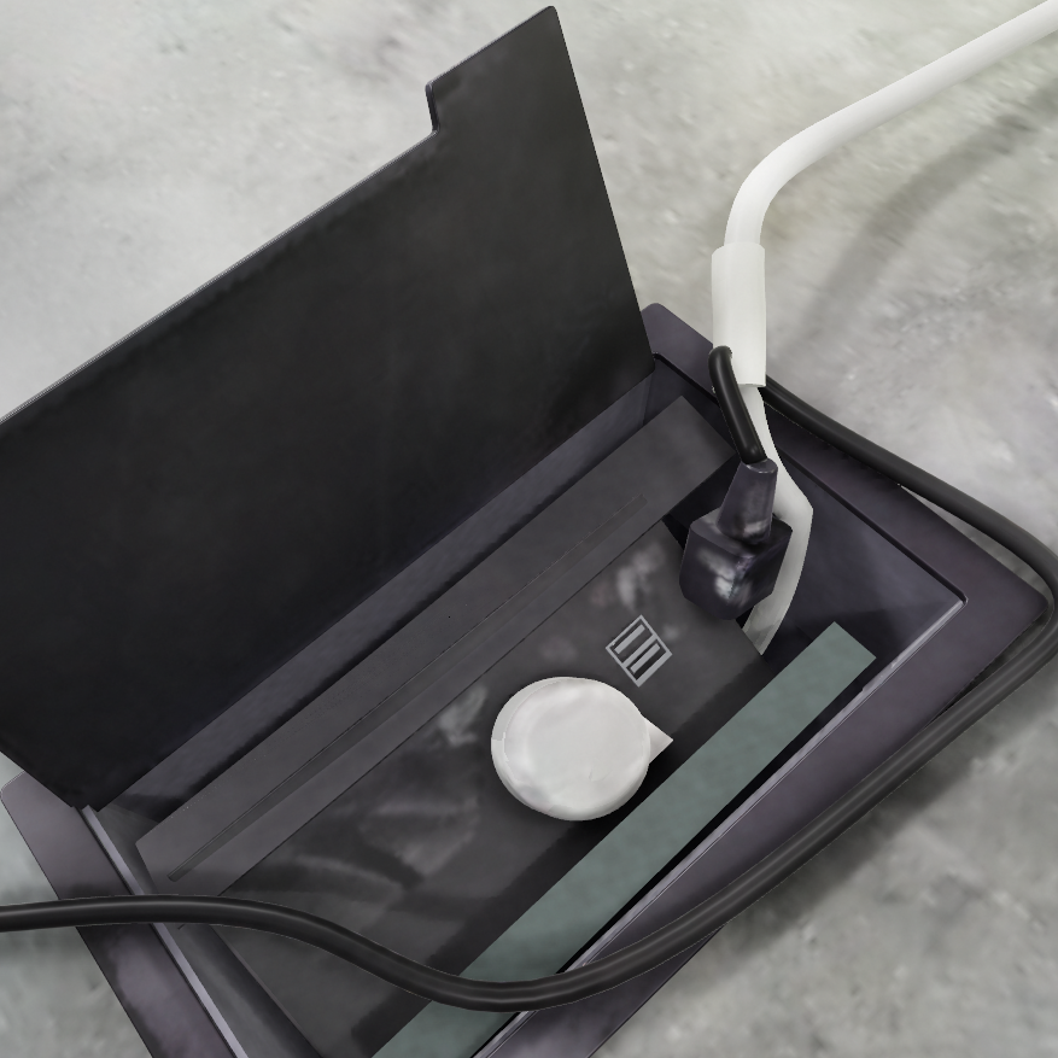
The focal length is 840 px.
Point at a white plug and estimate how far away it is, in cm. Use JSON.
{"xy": [568, 732], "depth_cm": 20.3}
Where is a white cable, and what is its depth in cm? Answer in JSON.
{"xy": [863, 116], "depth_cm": 24.5}
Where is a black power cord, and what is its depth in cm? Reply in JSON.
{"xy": [975, 705], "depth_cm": 19.1}
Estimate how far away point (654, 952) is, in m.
0.173
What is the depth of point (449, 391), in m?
0.214
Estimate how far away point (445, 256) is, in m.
0.199
